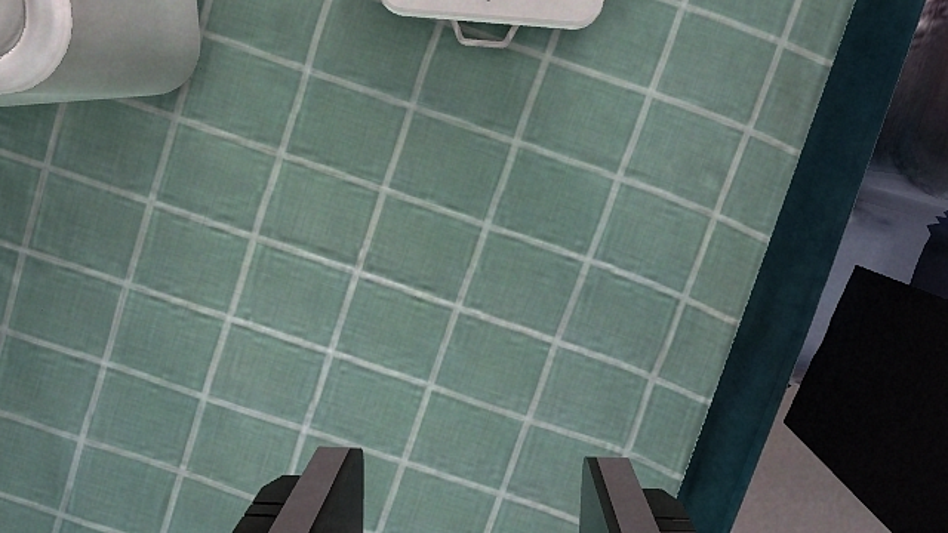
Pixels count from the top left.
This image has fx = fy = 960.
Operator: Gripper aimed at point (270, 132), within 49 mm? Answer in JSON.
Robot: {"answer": false}
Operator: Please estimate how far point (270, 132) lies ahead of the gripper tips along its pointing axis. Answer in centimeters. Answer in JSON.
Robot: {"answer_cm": 28.2}
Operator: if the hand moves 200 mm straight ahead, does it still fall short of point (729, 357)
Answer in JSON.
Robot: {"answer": true}
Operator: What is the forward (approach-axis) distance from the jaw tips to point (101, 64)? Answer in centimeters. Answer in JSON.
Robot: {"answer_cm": 17.9}
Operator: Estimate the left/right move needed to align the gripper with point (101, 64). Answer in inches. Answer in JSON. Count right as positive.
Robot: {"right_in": -5.0}
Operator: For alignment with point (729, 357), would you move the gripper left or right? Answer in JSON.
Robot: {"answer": "right"}
